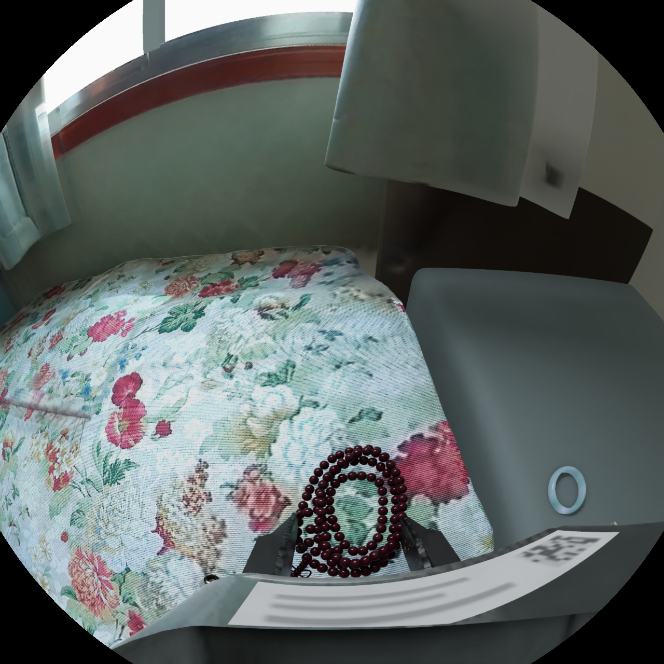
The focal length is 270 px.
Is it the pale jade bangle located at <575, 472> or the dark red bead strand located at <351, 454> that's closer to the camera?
the dark red bead strand
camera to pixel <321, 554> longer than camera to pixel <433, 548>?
yes
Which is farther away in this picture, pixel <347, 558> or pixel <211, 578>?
pixel <347, 558>
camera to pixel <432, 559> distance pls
69 mm
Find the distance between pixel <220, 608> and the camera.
9 mm
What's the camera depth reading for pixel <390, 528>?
109 mm
